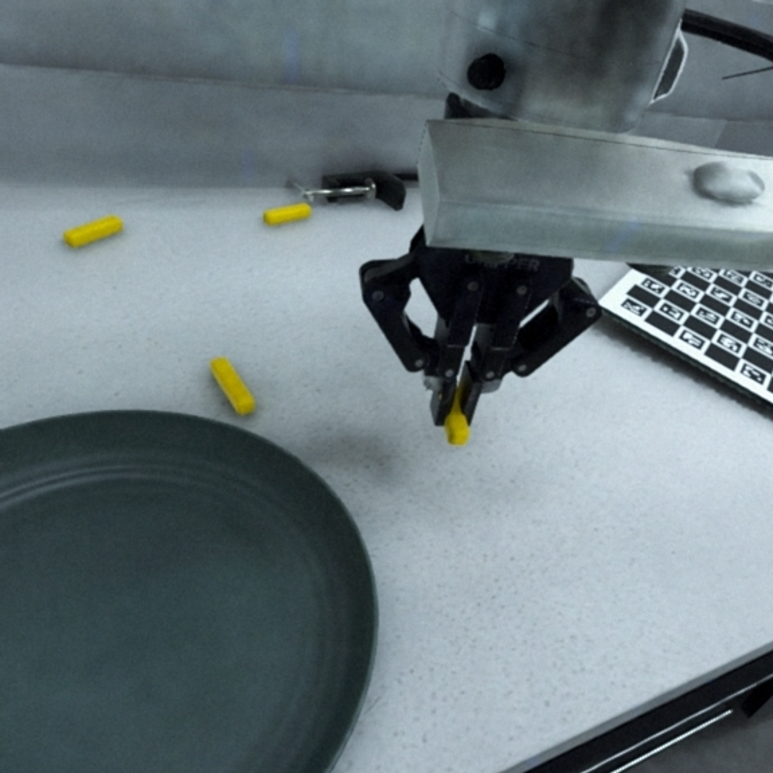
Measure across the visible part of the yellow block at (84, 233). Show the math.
Actual size ≈ 5.3 cm
Edges: (64, 241), (122, 221)
Size in the image = √((122 - 64)² + (241 - 221)²) = 61 px
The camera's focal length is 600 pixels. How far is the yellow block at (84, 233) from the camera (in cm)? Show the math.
Distance from the camera = focal length × actual size / size in the image = 600 × 5.3 / 61 = 52.1 cm
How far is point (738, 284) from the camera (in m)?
0.661
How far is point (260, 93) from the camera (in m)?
0.604
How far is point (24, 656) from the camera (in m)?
0.265
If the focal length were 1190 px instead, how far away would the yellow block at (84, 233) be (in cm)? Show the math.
Distance from the camera = focal length × actual size / size in the image = 1190 × 5.3 / 61 = 103.4 cm
